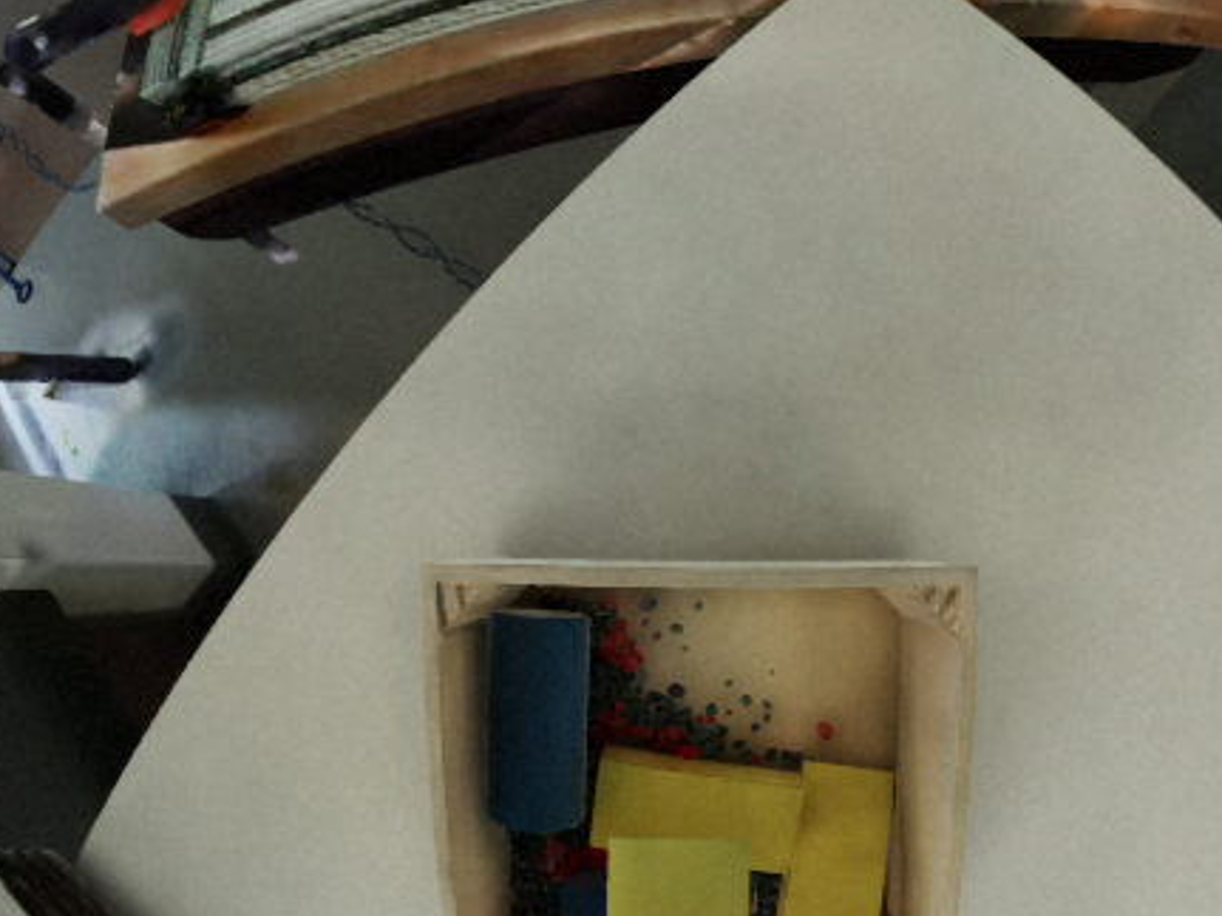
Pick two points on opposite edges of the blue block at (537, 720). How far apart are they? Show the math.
Physical size ~ 2.7 cm
Endpoints: (487, 719), (586, 721)
Size in pixels = sqrt((586 - 487)**2 + (721 - 719)**2) = 99 px
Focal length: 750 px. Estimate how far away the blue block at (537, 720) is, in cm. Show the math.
Distance from the camera = focal length * physical size / size in pixels = 750 * 2.7 / 99 = 20.5 cm
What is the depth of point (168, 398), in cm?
96.6
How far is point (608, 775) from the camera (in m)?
0.20
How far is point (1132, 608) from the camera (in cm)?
22.8
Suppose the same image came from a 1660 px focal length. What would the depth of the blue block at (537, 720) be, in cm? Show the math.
Distance from the camera = focal length * physical size / size in pixels = 1660 * 2.7 / 99 = 45.3 cm
